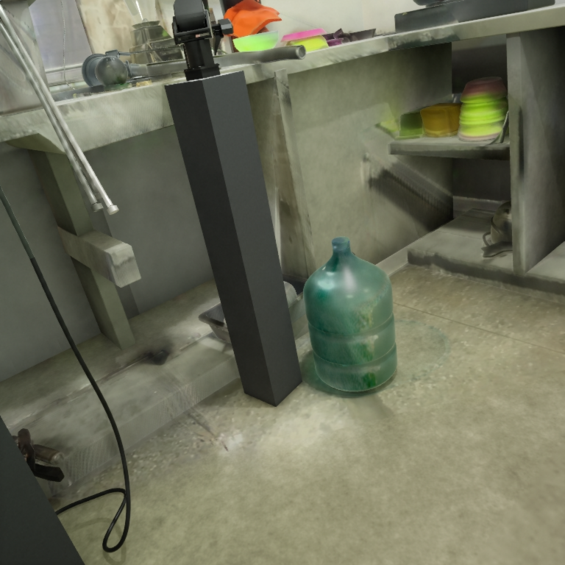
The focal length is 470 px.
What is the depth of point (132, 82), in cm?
144.5
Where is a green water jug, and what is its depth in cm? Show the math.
Pixel: (367, 329)
Endpoints: (342, 250), (360, 391)
Apparent size = sqrt((360 - 342)**2 + (391 - 250)**2) = 142 px
Physical size ~ 44.1 cm
Distance from the camera = focal length * physical size / apparent size = 470 * 44.1 / 142 = 146.0 cm
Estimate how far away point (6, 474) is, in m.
0.877
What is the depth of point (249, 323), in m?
1.378
